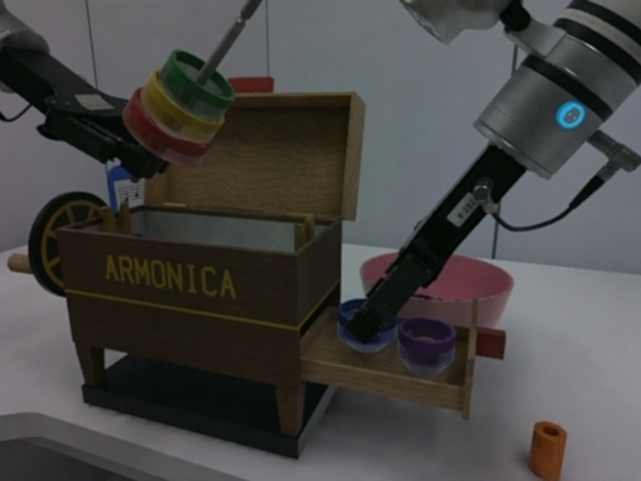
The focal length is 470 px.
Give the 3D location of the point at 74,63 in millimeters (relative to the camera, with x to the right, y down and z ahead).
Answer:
(-498, -358, 943)

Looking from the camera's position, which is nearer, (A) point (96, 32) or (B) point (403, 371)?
(B) point (403, 371)

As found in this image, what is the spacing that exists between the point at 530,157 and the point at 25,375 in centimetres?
46.7

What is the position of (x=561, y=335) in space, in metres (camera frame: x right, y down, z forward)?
(0.265, 0.104, 0.533)

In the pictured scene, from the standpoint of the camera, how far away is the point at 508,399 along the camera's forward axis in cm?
41.6

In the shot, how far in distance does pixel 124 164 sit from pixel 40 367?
243 millimetres

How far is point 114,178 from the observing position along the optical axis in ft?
1.949

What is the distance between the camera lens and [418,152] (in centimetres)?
80.2

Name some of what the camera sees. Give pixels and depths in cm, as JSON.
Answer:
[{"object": "hollow orange-brown cylinder", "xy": [550, 447], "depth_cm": 32.0}, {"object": "purple rimmed glass", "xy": [427, 343], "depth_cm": 30.7}, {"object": "armonica", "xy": [269, 241], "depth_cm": 40.8}]

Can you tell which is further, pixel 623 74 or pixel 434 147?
pixel 434 147

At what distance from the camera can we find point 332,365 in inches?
12.34

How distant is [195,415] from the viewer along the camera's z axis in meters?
0.358

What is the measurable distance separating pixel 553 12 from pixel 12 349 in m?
0.813

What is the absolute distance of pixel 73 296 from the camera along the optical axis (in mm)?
366

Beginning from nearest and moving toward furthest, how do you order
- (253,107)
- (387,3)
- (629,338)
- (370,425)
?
(370,425), (253,107), (629,338), (387,3)

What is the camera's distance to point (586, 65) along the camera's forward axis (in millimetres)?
249

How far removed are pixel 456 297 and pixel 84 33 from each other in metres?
0.905

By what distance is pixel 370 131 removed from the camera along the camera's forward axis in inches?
32.33
